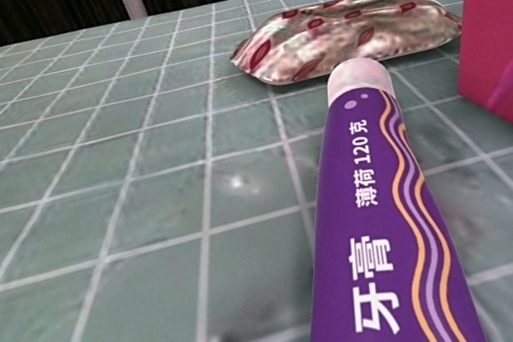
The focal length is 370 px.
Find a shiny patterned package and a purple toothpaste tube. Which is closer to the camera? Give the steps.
Shiny patterned package: at (306, 49), depth ≈ 22.5 cm
Purple toothpaste tube: at (397, 240), depth ≈ 10.2 cm
Compare the depths: 10.2 < 22.5
Closer: purple toothpaste tube
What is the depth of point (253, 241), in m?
0.14
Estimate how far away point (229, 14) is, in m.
0.41
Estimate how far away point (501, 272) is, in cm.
11.3
